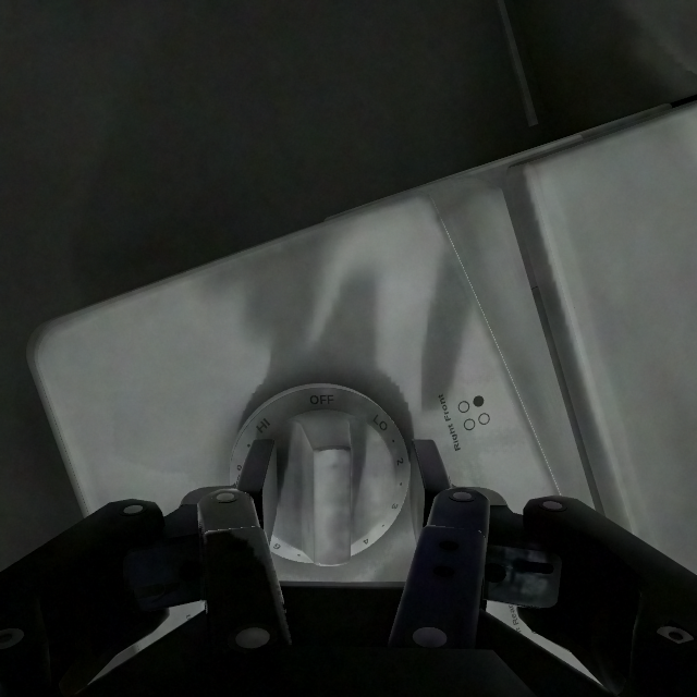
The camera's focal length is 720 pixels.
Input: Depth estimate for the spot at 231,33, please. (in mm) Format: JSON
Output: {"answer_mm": 307}
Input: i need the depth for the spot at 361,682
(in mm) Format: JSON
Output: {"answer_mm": 66}
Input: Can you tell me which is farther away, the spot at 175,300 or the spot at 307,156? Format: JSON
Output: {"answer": "spot at 307,156"}
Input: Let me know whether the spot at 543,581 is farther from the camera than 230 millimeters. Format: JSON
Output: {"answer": false}
